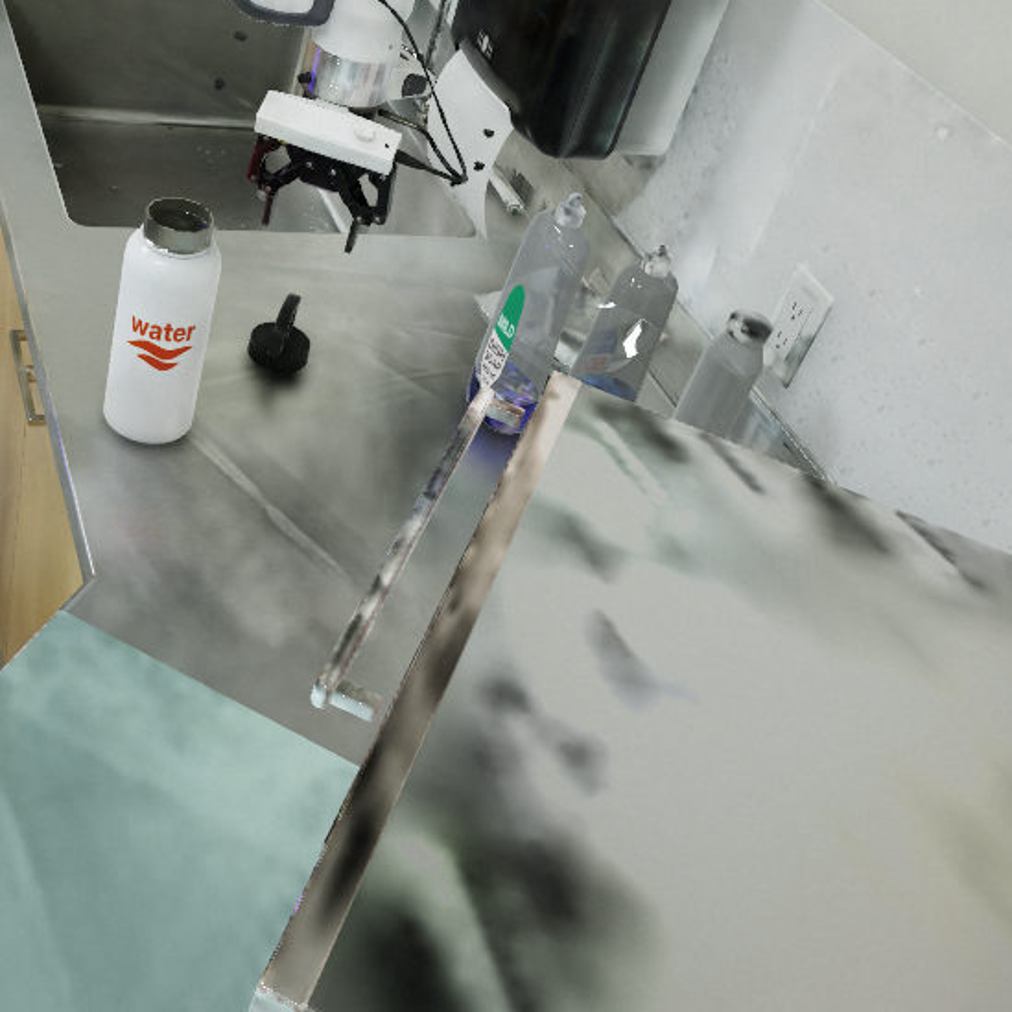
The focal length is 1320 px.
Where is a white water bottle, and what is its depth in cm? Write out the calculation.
Location: (174, 341)
Edges: (138, 442), (184, 199)
Size in the image = √((184 − 138)² + (442 − 199)²) = 247 px
Physical size ≈ 24.3 cm
Distance = focal length × physical size ÷ size in the image = 1320 × 24.3 ÷ 247 = 129.9 cm
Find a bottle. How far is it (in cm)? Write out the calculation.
Location: (732, 360)
Edges: (700, 358), (753, 384)
Size in the image = √((753 − 700)² + (384 − 358)²) = 59 px
Physical size ≈ 5.8 cm
Distance = focal length × physical size ÷ size in the image = 1320 × 5.8 ÷ 59 = 129.8 cm
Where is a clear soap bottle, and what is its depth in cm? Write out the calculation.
Location: (636, 317)
Edges: (597, 315), (659, 340)
Size in the image = √((659 − 597)² + (340 − 315)²) = 67 px
Physical size ≈ 7.2 cm
Distance = focal length × physical size ÷ size in the image = 1320 × 7.2 ÷ 67 = 141.9 cm
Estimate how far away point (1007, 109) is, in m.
1.14
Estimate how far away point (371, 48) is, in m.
1.22
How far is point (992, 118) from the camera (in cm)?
115.7
